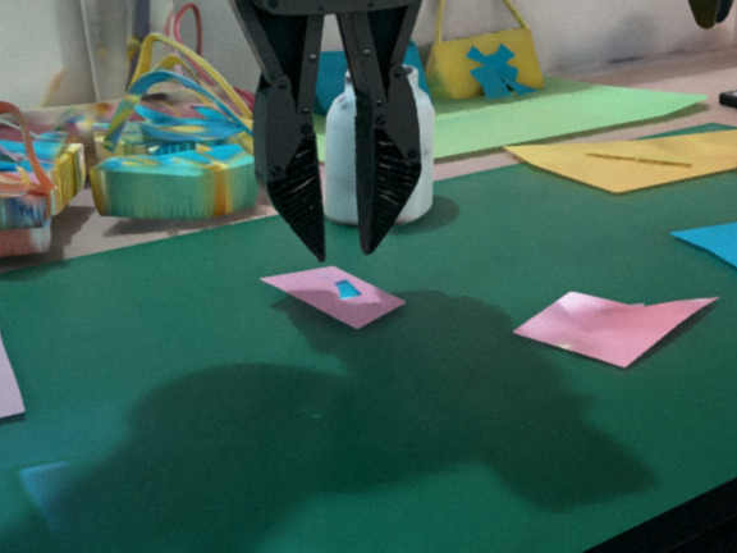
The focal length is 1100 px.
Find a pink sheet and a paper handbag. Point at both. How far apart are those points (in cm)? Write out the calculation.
Pink sheet: pixel (584, 320), depth ~ 52.6 cm
Paper handbag: pixel (190, 190), depth ~ 69.3 cm
Gap across the image ~ 23.7 cm
Depth gap = 69.3 - 52.6 = 16.7 cm
Total distance = sqrt(gap across the image**2 + depth gap**2) = sqrt(23.7**2 + 16.7**2) = 29.0 cm
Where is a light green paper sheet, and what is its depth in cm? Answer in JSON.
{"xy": [530, 115], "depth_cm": 96.0}
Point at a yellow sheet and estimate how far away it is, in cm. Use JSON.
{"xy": [580, 163], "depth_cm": 80.5}
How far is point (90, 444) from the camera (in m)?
0.434
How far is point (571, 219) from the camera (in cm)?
69.1
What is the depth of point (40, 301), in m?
0.582
